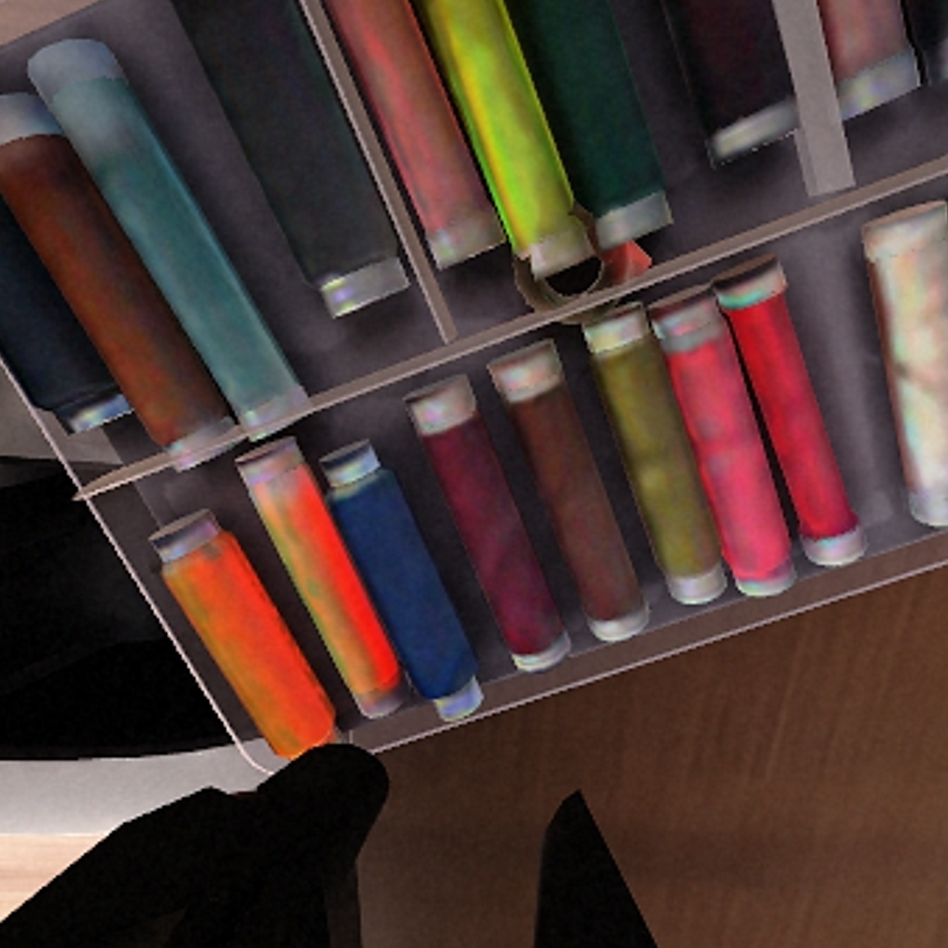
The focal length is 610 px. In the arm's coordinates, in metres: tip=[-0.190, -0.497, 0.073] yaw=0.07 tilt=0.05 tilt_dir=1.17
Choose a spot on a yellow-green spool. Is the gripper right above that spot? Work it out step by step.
Yellow-green spool: pixel (496, 138)
Spot straight below the gripper: (476, 615)
Offset right in the picture: about 0.005 m
Offset up in the picture: about 0.095 m
Picture right, in the arm's axes = (cos(yaw), sin(yaw)) = (cos(0.07), sin(0.07)) = (0.998, 0.070)
Picture up, in the arm's axes = (-sin(yaw), cos(yaw)) = (-0.070, 0.998)
Move = offset right * picture right + offset up * picture up = 0.005 * (0.998, 0.070) + 0.095 * (-0.070, 0.998) = (-0.002, 0.095) m
New position = tip + move = (-0.190, -0.497) + (-0.002, 0.095) = (-0.192, -0.402) m
Length of the move = sqrt((-0.002)^2 + 0.095^2) = 0.095 m
Lined up (within 0.02 m)? 0.095 >= 0.02, so no
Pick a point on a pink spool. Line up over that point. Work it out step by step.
Pink spool: pixel (708, 418)
Spot straight below the gripper: (476, 615)
Offset right in the picture: about 0.044 m
Offset up in the picture: about 0.048 m
Picture right, in the arm's axes = (cos(yaw), sin(yaw)) = (cos(0.07), sin(0.07)) = (0.998, 0.070)
Picture up, in the arm's axes = (-sin(yaw), cos(yaw)) = (-0.070, 0.998)
Move = offset right * picture right + offset up * picture up = 0.044 * (0.998, 0.070) + 0.048 * (-0.070, 0.998) = (0.041, 0.051) m
New position = tip + move = (-0.190, -0.497) + (0.041, 0.051) = (-0.149, -0.446) m
Length of the move = sqrt(0.041^2 + 0.051^2) = 0.065 m
Already lined up (within 0.02 m)? 0.065 >= 0.02, so no
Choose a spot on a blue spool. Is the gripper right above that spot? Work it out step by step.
Blue spool: pixel (409, 608)
Spot straight below the gripper: (476, 615)
Offset right in the picture: about -0.013 m
Offset up in the picture: about 0.010 m
Picture right, in the arm's axes = (cos(yaw), sin(yaw)) = (cos(0.07), sin(0.07)) = (0.998, 0.070)
Picture up, in the arm's axes = (-sin(yaw), cos(yaw)) = (-0.070, 0.998)
Move = offset right * picture right + offset up * picture up = -0.013 * (0.998, 0.070) + 0.010 * (-0.070, 0.998) = (-0.014, 0.009) m
New position = tip + move = (-0.190, -0.497) + (-0.014, 0.009) = (-0.204, -0.488) m
Length of the move = sqrt((-0.014)^2 + 0.009^2) = 0.017 m
Lined up (within 0.02 m)? 0.017 < 0.02, so yes
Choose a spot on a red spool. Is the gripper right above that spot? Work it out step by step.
Red spool: pixel (806, 482)
Spot straight below the gripper: (476, 615)
Offset right in the picture: about 0.066 m
Offset up in the picture: about 0.034 m
Picture right, in the arm's axes = (cos(yaw), sin(yaw)) = (cos(0.07), sin(0.07)) = (0.998, 0.070)
Picture up, in the arm's axes = (-sin(yaw), cos(yaw)) = (-0.070, 0.998)
Move = offset right * picture right + offset up * picture up = 0.066 * (0.998, 0.070) + 0.034 * (-0.070, 0.998) = (0.063, 0.039) m
New position = tip + move = (-0.190, -0.497) + (0.063, 0.039) = (-0.127, -0.458) m
Length of the move = sqrt(0.063^2 + 0.039^2) = 0.074 m
Lined up (within 0.02 m)? 0.074 >= 0.02, so no
